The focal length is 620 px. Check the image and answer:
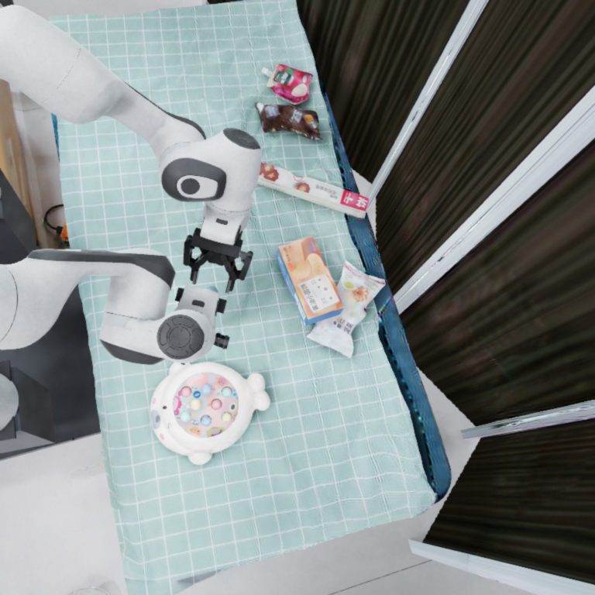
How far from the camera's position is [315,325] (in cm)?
147.1

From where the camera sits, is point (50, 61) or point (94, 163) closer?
point (50, 61)

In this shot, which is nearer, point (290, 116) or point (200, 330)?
point (200, 330)

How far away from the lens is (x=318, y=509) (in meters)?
1.35

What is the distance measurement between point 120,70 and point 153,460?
1.00m

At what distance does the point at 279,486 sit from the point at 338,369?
296mm

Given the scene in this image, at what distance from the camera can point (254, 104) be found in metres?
1.64

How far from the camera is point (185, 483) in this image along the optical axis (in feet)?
4.37

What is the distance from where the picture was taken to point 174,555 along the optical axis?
1286mm

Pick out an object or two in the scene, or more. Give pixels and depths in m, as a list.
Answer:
- white mole toy (189, 395): 1.347 m
- white snack bag (342, 326): 1.455 m
- dark brown snack bag (277, 115): 1.591 m

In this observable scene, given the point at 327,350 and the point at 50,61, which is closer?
the point at 50,61

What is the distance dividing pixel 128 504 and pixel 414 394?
684 millimetres

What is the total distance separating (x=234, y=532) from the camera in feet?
4.31

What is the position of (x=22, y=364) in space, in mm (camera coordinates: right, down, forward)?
(-825, 201, 1861)

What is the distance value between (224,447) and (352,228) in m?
0.63

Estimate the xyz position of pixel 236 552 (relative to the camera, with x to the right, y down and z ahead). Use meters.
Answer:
(-0.128, 0.538, 1.304)

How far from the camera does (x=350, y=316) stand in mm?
1463

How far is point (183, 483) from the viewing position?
52.40 inches
